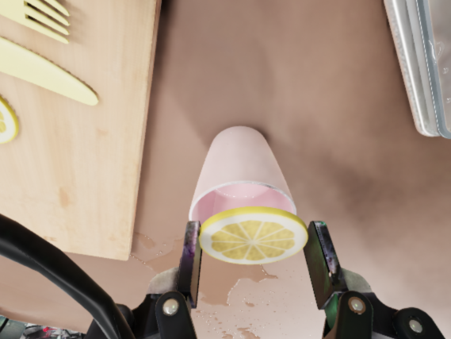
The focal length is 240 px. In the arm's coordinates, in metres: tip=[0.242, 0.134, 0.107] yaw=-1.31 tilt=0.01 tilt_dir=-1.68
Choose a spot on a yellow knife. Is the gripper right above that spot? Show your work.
Yellow knife: at (14, 63)
Spot straight below the gripper: (245, 147)
Gap right in the image ≈ -0.151 m
Gap up in the image ≈ 0.056 m
Image right, in the arm's axes = (cos(yaw), sin(yaw)) = (cos(-1.31), sin(-1.31)) = (0.258, -0.966)
Image up, in the arm's axes = (-sin(yaw), cos(yaw)) = (0.966, 0.258)
Move = gap right × image right + gap up × image up = -0.151 × (0.258, -0.966) + 0.056 × (0.966, 0.258) = (0.015, 0.160) m
Goal = tip + move = (0.242, 0.134) + (0.015, 0.160) = (0.257, 0.294) m
Distance to move = √(0.015² + 0.160²) = 0.161 m
Lined up (within 0.02 m)? 0.161 ≥ 0.02, so no
